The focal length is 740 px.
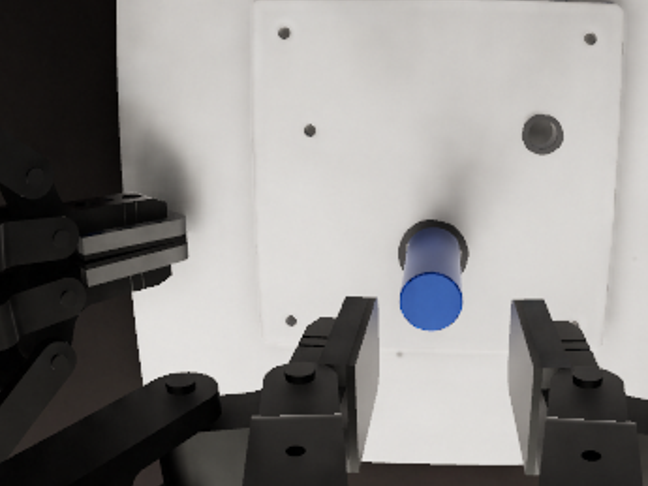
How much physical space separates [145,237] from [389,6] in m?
0.099

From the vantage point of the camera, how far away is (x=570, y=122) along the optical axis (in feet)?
0.674

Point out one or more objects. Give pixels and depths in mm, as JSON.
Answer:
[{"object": "blue peg", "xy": [438, 286], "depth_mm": 183}]

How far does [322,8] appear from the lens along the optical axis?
20.8 centimetres

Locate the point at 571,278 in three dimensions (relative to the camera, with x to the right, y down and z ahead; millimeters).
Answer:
(76, 12, 218)

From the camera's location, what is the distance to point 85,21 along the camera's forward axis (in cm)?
23.6

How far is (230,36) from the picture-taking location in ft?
0.730

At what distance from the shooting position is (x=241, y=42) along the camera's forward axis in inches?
8.76

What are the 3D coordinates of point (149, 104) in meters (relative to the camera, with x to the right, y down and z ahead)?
(-0.057, -0.044, 0.233)

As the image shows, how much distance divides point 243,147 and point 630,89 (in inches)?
4.82

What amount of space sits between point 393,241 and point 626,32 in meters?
0.096

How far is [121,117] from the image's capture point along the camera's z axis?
0.236m

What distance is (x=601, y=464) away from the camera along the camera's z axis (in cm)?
8.0

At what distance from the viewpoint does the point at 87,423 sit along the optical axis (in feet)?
0.341
